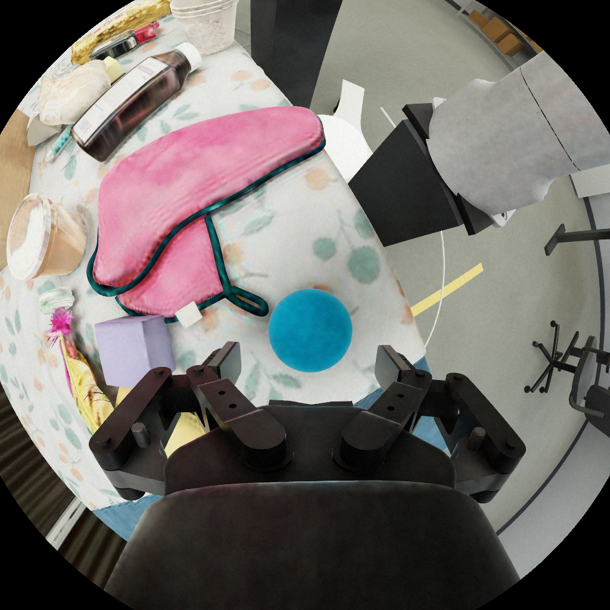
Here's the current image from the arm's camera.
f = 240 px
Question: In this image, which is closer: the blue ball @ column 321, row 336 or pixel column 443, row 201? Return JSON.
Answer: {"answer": "blue ball @ column 321, row 336"}

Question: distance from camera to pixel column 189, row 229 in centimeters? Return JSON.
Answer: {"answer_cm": 17.5}

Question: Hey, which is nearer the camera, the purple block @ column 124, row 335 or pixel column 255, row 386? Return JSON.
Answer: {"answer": "purple block @ column 124, row 335"}

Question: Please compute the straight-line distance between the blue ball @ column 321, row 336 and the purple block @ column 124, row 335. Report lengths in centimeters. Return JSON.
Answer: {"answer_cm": 14.1}

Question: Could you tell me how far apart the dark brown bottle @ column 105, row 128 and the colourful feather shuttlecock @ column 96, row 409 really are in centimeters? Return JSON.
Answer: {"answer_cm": 26.1}

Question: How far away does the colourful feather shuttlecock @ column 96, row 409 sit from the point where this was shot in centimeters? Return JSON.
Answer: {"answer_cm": 14.8}

